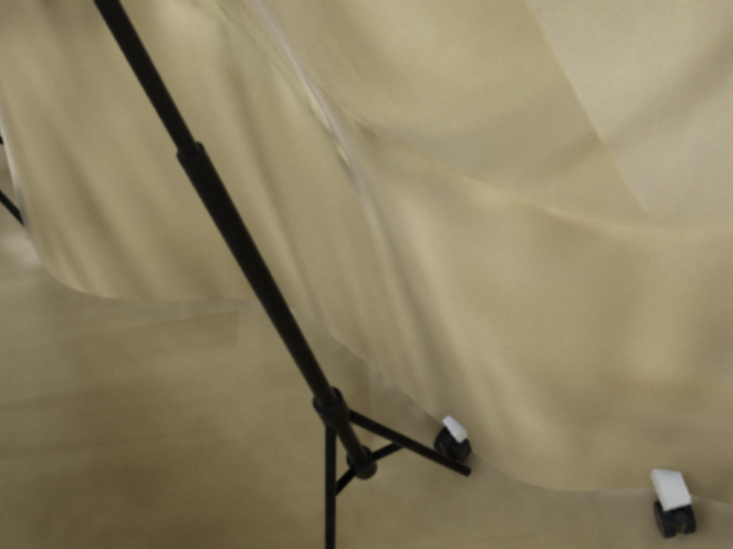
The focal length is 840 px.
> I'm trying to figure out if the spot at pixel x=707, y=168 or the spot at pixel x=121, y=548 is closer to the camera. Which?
spot at pixel x=707, y=168
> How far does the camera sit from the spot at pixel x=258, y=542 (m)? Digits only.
1.33
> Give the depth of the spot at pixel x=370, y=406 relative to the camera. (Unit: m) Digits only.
1.43
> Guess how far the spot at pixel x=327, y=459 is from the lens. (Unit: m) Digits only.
1.15
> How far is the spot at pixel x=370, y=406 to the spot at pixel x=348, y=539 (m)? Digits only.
0.22
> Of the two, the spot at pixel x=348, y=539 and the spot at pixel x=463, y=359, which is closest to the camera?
spot at pixel x=463, y=359
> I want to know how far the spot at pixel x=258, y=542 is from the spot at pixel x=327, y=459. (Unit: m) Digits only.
0.28
